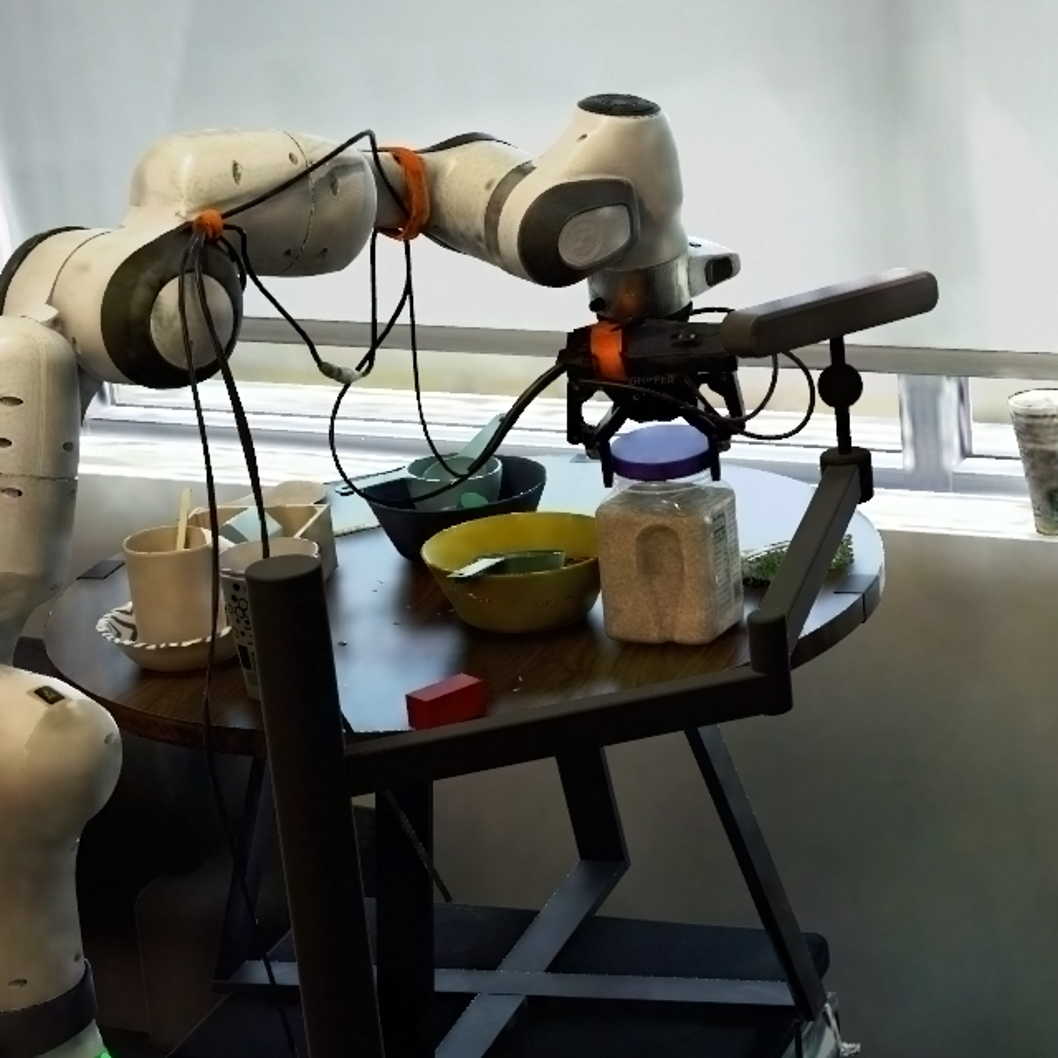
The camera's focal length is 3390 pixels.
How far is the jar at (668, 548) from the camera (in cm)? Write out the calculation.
Real span ~ 14.1 cm
Edge pixels: (663, 481), (675, 641)
Apparent span = sqrt((675 - 663)**2 + (641 - 481)**2) = 160 px
Depth = focal length * real span / apparent span = 3390 * 14.1 / 160 = 298.7 cm
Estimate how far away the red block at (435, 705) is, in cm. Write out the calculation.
Real span ~ 6.6 cm
Edge pixels: (408, 715), (484, 690)
Apparent span = sqrt((484 - 408)**2 + (715 - 690)**2) = 80 px
Depth = focal length * real span / apparent span = 3390 * 6.6 / 80 = 279.7 cm
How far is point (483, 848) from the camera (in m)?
4.151
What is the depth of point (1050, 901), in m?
3.859
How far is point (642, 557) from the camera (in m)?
2.900
